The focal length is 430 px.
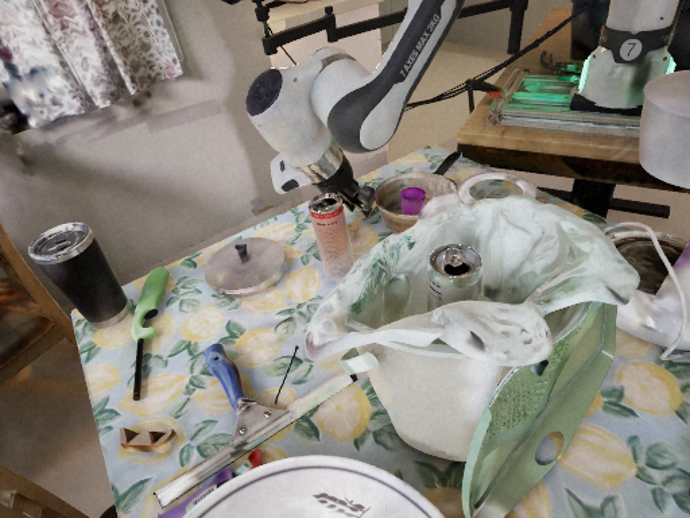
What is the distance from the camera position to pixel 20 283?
1442 mm

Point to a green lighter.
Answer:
(157, 293)

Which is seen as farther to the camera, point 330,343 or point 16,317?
point 16,317

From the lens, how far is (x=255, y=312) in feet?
2.401

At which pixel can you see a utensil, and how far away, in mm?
(263,426), 555 mm

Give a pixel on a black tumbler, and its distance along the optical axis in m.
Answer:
(84, 263), 0.663 m

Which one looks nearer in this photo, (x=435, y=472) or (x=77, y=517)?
(x=435, y=472)

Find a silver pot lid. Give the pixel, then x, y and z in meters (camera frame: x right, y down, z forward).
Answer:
(241,274), at (-0.185, 0.028, 0.777)

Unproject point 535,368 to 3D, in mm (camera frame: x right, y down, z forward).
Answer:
(153, 88, 347)

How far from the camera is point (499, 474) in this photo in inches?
17.95

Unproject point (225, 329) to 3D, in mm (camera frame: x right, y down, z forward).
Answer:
(-195, 116, 708)

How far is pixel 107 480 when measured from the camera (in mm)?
1333

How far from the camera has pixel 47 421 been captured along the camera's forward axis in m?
1.526

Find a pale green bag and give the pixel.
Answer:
(520, 266)

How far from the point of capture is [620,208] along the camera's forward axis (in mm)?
1998

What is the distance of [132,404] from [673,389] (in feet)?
2.364

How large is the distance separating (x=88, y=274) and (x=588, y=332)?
0.704 metres

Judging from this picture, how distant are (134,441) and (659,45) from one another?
3.600 ft

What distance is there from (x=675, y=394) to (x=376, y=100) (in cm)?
52.1

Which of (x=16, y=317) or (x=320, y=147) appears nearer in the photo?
(x=320, y=147)

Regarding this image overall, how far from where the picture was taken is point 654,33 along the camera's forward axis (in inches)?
31.29

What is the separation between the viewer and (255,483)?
1.484 ft
